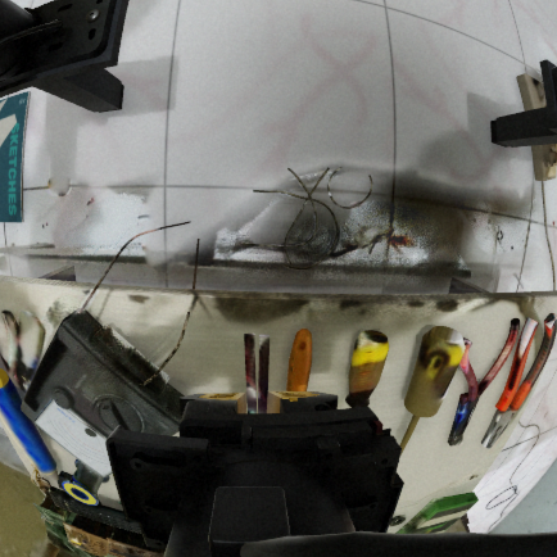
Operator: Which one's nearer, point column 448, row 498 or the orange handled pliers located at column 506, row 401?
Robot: orange handled pliers located at column 506, row 401
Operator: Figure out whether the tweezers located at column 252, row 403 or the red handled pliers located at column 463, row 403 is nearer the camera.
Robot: tweezers
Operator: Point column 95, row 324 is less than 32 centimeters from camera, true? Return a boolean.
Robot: True
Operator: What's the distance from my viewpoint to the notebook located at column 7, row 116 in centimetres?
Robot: 28.8
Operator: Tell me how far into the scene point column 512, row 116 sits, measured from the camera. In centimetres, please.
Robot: 30.4
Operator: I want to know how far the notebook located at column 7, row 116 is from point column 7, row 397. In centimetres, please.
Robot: 44.8
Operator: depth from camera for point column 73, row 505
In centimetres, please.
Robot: 25.9
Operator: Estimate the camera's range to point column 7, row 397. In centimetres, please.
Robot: 20.5
